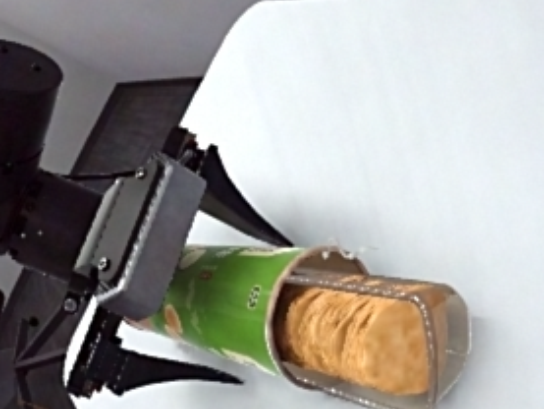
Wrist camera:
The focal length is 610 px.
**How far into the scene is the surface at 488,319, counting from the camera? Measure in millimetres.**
The depth is 256 millimetres.

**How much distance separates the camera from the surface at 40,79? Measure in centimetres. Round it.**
About 29 centimetres.

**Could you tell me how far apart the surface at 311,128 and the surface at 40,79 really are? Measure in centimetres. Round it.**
21 centimetres or so.

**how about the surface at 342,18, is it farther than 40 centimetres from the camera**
Yep

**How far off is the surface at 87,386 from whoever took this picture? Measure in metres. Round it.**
Roughly 0.32 metres from the viewpoint.

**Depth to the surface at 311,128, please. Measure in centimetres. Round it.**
44 centimetres, roughly.

